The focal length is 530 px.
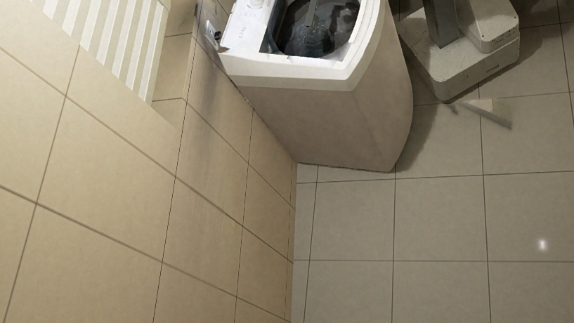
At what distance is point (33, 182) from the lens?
1.30 m

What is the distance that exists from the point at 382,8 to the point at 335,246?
1.25m

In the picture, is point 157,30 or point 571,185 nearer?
point 157,30

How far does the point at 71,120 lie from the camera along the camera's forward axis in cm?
144.0

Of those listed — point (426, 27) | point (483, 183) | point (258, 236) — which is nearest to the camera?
point (258, 236)

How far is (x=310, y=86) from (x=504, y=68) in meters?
1.31

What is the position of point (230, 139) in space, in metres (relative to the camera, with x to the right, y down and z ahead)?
(-0.244, -0.096, 2.324)

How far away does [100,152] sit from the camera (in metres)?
1.53

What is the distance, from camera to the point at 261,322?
2.39 meters

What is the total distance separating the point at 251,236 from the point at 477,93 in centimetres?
149.2

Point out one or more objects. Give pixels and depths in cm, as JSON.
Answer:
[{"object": "white washing machine", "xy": [348, 133], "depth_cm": 254.3}, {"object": "grey bar", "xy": [310, 21], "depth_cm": 217.1}]

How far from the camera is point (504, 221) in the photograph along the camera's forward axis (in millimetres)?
2548

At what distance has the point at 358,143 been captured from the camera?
2.62m

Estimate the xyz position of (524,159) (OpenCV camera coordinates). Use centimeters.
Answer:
(120.2, -0.9, 264.1)

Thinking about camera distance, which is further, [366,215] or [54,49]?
[366,215]

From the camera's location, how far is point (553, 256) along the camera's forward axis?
2.40m

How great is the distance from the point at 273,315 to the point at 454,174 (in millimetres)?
1167

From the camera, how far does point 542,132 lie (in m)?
2.67
